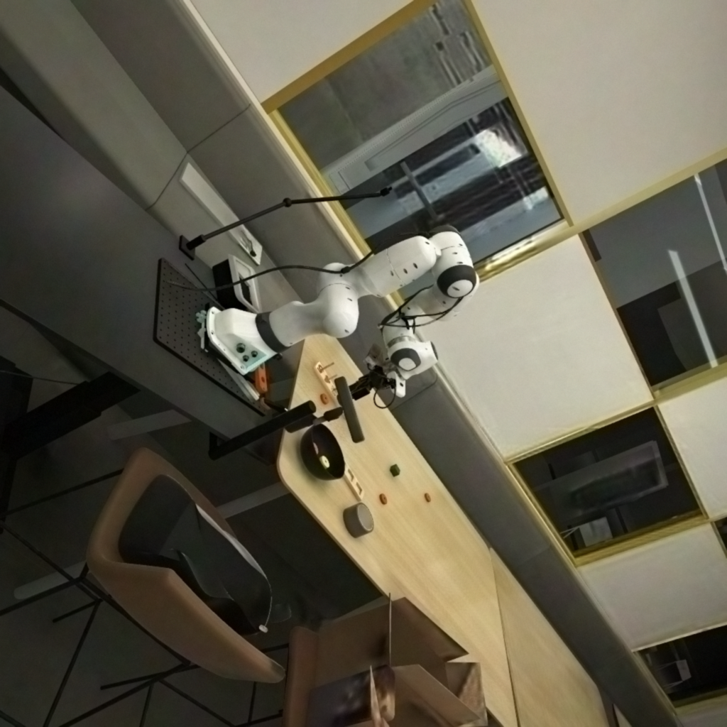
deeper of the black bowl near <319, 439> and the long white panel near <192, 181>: the long white panel
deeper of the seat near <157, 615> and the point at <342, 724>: the point at <342, 724>
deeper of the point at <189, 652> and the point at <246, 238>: the point at <246, 238>
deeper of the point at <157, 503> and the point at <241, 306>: the point at <241, 306>
